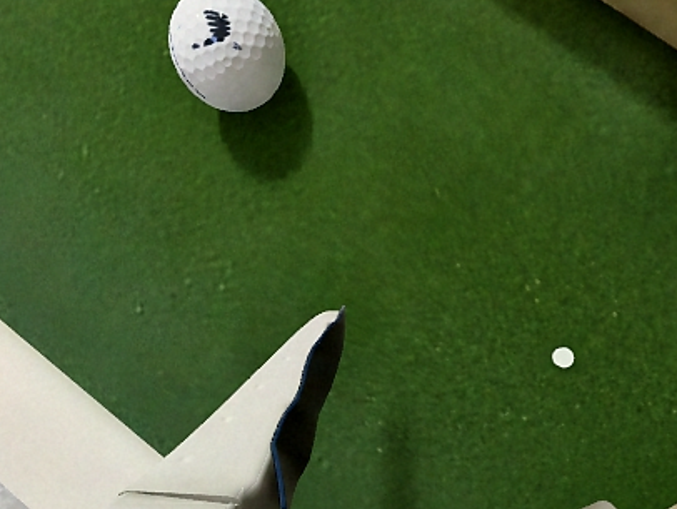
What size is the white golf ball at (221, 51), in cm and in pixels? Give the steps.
Real size ≈ 4.1 cm
Edges: (187, 86), (266, 7)
Size in the image = √((266 − 187)² + (86 − 7)²) = 112 px
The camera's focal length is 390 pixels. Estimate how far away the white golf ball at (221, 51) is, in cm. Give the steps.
Depth = focal length × real size / size in the image = 390 × 4.1 / 112 = 14.3 cm
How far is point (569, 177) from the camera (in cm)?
15.6
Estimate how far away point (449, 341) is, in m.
0.166
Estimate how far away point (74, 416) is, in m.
0.204
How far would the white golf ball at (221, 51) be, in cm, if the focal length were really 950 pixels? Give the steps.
Depth = focal length × real size / size in the image = 950 × 4.1 / 112 = 34.8 cm
